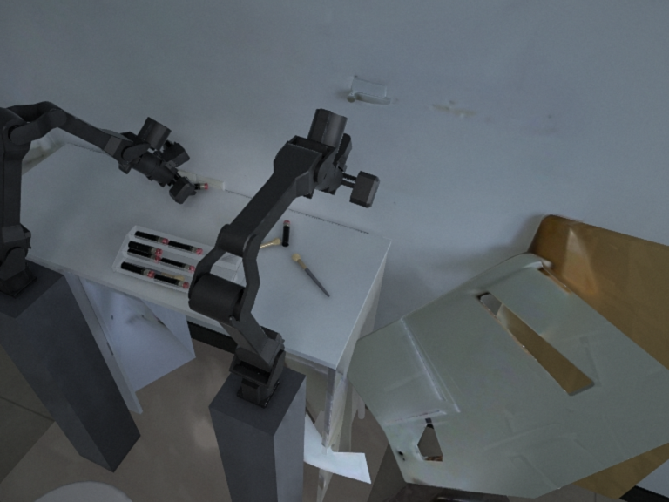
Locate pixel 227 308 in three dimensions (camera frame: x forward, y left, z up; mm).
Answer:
(672, 140, -75)

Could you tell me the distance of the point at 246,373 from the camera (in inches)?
36.68

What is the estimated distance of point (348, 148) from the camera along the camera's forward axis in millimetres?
942

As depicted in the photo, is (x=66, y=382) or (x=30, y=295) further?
(x=66, y=382)

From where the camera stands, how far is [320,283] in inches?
46.99

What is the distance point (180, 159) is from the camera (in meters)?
1.309

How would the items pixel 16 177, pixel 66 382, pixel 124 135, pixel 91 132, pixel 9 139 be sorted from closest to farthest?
pixel 9 139
pixel 16 177
pixel 91 132
pixel 124 135
pixel 66 382

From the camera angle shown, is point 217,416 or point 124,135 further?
point 124,135

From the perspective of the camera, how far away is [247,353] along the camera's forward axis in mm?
891

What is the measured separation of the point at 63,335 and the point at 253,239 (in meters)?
0.822

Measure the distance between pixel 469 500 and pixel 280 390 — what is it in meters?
0.639

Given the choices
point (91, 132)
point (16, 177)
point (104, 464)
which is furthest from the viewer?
point (104, 464)

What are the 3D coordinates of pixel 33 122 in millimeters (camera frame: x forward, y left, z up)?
(966, 568, 243)

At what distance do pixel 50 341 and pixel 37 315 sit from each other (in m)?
0.094

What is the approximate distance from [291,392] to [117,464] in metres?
1.025

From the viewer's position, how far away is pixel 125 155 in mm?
1175

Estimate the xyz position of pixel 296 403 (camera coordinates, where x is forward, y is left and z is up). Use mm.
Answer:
(1036, 77, -310)

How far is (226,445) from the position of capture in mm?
1079

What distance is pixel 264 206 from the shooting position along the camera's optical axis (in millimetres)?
722

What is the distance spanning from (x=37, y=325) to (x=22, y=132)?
447 millimetres

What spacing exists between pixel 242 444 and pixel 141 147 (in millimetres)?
707

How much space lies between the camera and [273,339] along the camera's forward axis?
899mm

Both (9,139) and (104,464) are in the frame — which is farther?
(104,464)
